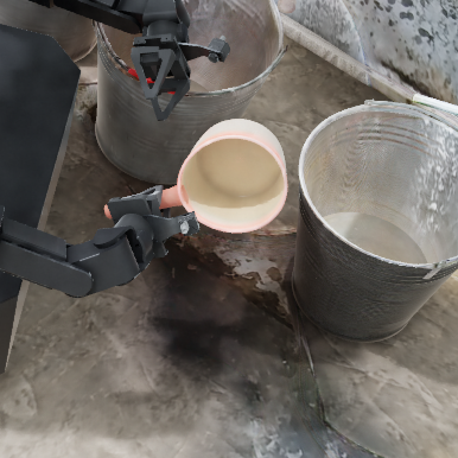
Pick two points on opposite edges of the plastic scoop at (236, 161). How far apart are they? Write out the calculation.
Physical size ~ 17.2 cm
Edges: (212, 227), (252, 121)
Apparent size = sqrt((252 - 212)**2 + (227 - 121)**2) = 113 px
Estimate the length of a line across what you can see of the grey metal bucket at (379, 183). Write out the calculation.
Physical size ~ 31.7 cm
Edges: (306, 142), (444, 281)
Apparent size = sqrt((444 - 306)**2 + (281 - 142)**2) = 196 px
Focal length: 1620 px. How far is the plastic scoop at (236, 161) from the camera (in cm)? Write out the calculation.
Depth = focal length * physical size / apparent size = 1620 * 17.2 / 113 = 246.6 cm
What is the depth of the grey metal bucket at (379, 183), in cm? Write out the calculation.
Depth = focal length * physical size / apparent size = 1620 * 31.7 / 196 = 262.0 cm
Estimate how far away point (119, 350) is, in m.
2.684
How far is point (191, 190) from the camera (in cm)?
249.4
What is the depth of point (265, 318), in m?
2.776
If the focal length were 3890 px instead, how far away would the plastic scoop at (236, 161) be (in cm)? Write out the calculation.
Depth = focal length * physical size / apparent size = 3890 * 17.2 / 113 = 592.1 cm
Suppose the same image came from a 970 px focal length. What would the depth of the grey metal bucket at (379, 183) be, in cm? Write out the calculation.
Depth = focal length * physical size / apparent size = 970 * 31.7 / 196 = 156.9 cm
